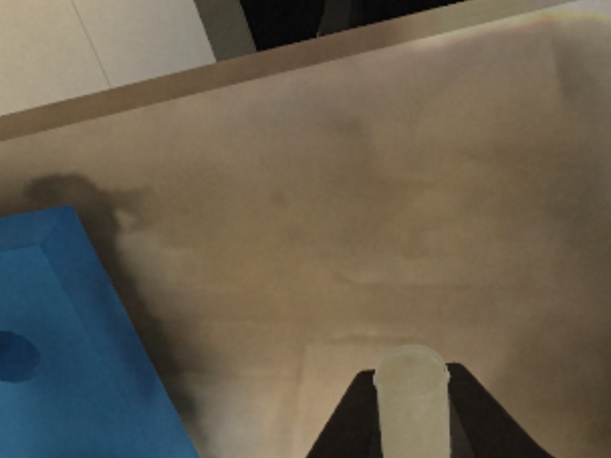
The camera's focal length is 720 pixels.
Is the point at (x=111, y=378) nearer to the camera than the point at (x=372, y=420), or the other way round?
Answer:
point at (x=372, y=420)
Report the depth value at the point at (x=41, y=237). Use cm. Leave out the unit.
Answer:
13
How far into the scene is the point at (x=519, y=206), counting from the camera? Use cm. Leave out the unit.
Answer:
13
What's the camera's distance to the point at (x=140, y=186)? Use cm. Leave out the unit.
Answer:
14
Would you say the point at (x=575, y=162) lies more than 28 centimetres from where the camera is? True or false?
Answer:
False.
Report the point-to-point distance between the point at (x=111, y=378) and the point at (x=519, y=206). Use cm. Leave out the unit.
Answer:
8
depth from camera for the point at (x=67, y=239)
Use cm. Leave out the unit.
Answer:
14
